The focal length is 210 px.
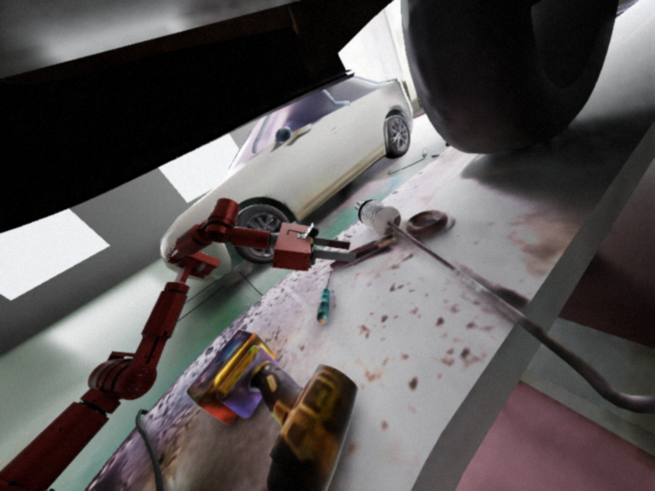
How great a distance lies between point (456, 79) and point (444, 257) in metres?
0.350

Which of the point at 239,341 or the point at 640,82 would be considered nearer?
the point at 239,341

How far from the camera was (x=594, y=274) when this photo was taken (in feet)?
2.391

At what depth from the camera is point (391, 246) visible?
49.2cm

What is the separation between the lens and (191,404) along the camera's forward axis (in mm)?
382

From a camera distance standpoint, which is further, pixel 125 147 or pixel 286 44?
pixel 286 44

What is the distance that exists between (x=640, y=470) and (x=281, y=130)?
2403 mm

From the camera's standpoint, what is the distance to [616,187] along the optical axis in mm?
363

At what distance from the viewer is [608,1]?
0.503 meters

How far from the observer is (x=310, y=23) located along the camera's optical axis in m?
0.281

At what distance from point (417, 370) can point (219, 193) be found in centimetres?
208.0

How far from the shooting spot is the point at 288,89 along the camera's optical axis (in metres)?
0.335

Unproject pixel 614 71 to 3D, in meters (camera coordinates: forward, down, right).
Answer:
(0.722, -0.600, 0.987)

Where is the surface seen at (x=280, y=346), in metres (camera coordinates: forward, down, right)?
(0.396, 0.190, -0.089)

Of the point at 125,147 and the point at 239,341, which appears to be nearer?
the point at 125,147

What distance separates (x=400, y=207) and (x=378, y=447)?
1.838ft

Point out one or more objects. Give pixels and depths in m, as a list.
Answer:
- slide hammer (375,213): 0.508 m
- thick ring (440,219): 0.444 m
- black power cord (142,412): 0.427 m
- red handled pliers (362,252): 0.507 m
- teal handled screwdriver (323,319): 0.376 m

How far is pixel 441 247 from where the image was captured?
0.408 meters
